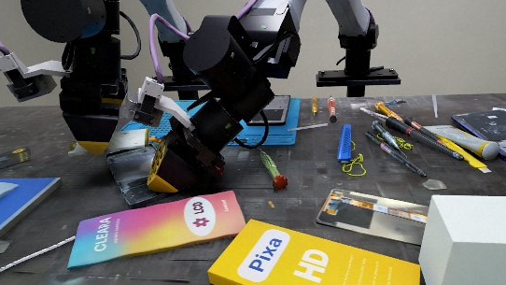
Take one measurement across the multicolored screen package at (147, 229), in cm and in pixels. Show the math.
True span: about 18.2 cm
Edges: (73, 245), (241, 211)
Span in the image = sqrt((241 - 73)^2 + (245 - 211)^2) = 171 px
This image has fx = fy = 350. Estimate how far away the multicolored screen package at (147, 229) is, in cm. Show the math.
Distance = focal length * true span / span in the image = 350 * 18.2 / 171 = 37.3 cm
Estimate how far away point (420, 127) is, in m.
0.578
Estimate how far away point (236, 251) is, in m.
0.334
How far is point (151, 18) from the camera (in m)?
0.412
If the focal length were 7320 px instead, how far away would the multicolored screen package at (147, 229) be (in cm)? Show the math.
Distance = focal length * true span / span in the image = 7320 * 18.2 / 171 = 779.1 cm
